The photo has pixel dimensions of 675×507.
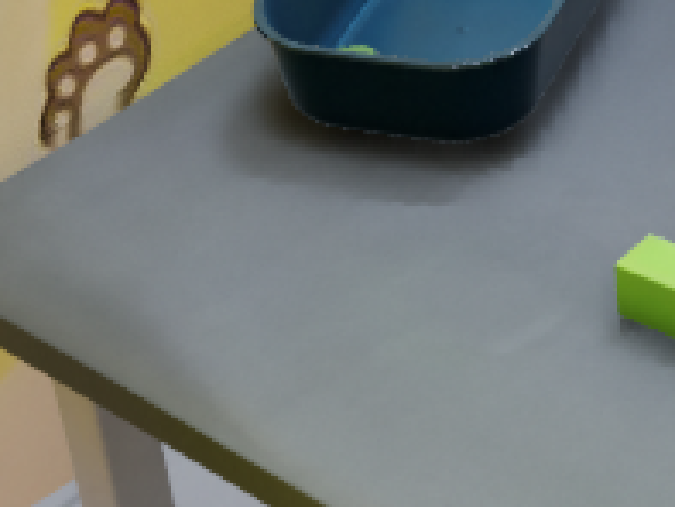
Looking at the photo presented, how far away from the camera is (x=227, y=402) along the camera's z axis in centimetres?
118.9

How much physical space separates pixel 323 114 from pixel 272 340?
0.176m

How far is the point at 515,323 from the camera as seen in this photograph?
1.210 meters

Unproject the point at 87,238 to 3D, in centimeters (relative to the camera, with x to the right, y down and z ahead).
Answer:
(-13.1, -0.8, 131.1)

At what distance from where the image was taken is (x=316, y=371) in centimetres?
119.9

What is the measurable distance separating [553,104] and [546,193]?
0.084m

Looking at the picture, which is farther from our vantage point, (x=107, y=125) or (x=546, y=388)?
(x=107, y=125)

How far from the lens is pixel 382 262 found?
1263mm

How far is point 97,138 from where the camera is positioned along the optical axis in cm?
138.6

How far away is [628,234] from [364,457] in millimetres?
204

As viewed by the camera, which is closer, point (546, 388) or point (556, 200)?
point (546, 388)

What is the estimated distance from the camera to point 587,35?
4.634 feet

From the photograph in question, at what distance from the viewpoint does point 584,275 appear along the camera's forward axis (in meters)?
1.234

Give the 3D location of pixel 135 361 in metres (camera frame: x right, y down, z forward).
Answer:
(-0.099, 0.053, 1.223)

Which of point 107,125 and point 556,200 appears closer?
point 556,200

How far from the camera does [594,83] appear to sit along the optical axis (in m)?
1.372

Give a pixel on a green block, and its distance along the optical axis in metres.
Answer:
(666,282), 1.171 metres

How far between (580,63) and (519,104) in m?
0.082
